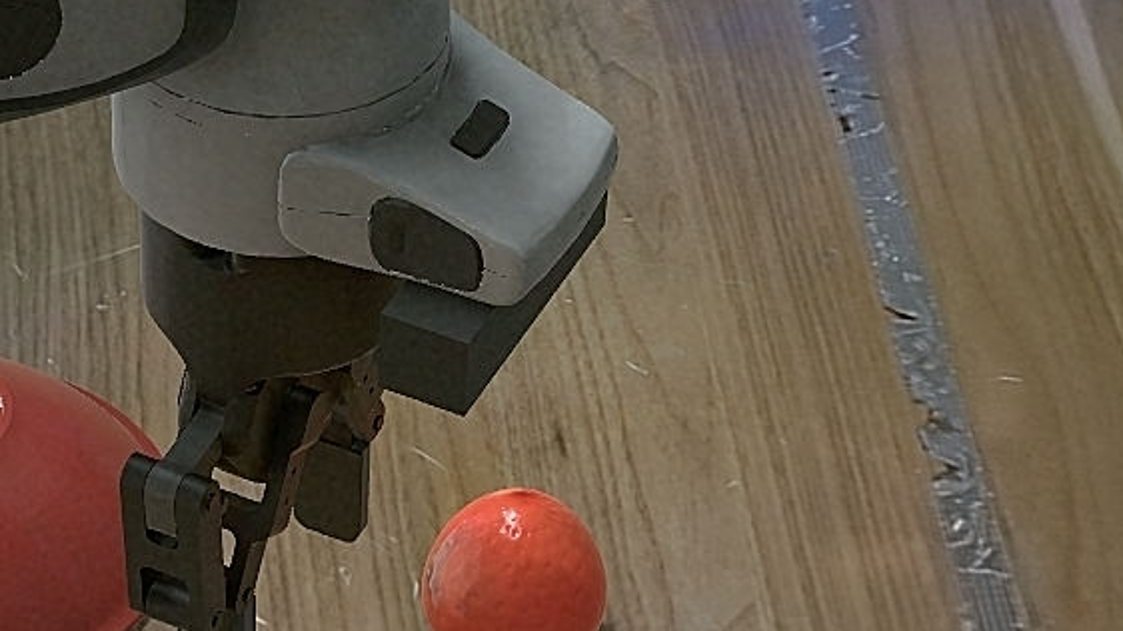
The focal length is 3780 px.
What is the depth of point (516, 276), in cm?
96.1
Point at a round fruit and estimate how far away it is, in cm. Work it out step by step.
Location: (496, 562)
Endpoints: (431, 626), (595, 544)
Span in the image = √((595 - 431)² + (626 - 544)²) = 183 px
Real span ≈ 5.9 cm
Distance from the camera = focal length × real span / span in the image = 3780 × 5.9 / 183 = 121.9 cm
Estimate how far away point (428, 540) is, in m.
1.27
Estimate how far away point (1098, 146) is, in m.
1.45
